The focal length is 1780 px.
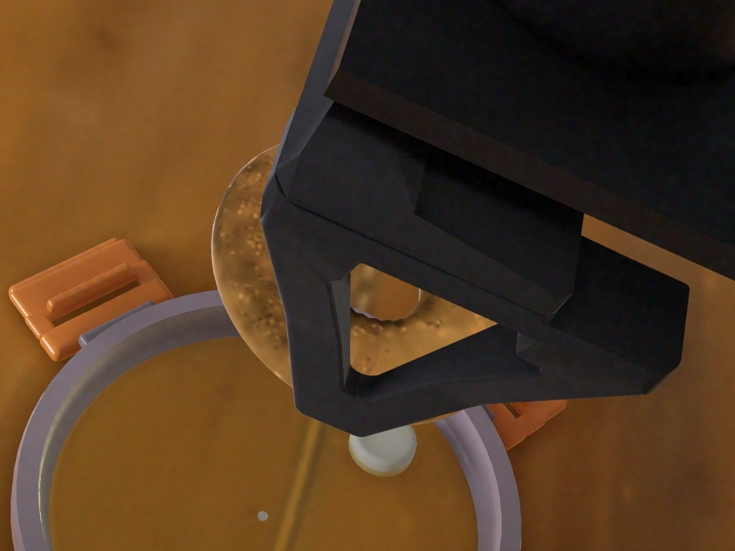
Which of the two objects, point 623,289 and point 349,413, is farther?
point 349,413

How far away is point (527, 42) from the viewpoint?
25.0 centimetres

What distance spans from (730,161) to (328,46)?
0.207 feet

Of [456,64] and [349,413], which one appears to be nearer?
[456,64]

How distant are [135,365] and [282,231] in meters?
0.183

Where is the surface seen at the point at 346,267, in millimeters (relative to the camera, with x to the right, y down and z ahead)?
(-3, -1, 263)

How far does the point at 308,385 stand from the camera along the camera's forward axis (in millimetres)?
315

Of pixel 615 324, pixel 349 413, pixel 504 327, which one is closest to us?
pixel 615 324

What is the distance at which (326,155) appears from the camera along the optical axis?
24.9 cm

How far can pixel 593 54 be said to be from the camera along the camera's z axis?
0.252 m

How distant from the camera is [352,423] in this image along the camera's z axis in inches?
12.71

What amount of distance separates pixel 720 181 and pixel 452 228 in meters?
0.038

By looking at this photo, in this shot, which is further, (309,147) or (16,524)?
(16,524)

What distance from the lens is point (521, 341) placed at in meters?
0.272

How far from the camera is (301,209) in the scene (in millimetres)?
254

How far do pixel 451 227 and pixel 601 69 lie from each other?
0.102 ft

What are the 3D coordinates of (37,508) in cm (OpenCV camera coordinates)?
(-7.3, 5.1, 39.3)

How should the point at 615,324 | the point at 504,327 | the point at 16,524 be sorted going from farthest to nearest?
the point at 16,524
the point at 504,327
the point at 615,324

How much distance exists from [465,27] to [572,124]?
0.020 m

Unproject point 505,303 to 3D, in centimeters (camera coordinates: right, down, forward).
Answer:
(2.0, 0.4, 26.0)

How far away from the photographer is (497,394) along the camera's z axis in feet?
0.965

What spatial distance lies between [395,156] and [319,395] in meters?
0.076

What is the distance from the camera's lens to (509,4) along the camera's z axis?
25.2cm
